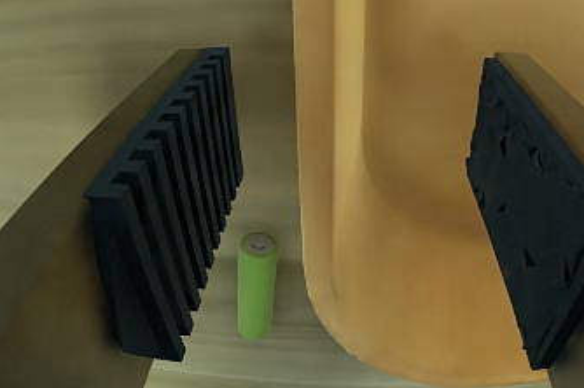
Laterally, the light green battery at (263,271) lies away from the gripper tips by 2.9 centimeters to the left.
The approach-axis offset between the TCP and the light green battery at (263,271) is 4.5 centimeters.
The range from the camera to the spot at pixel (434,124) is 13.7 centimeters.
Centering the tool tip on the spot at pixel (434,124) calls for a sideways translation of 2.6 centimeters to the right.
In the wrist camera image, pointing straight at the light green battery at (263,271) requires the gripper to move down.
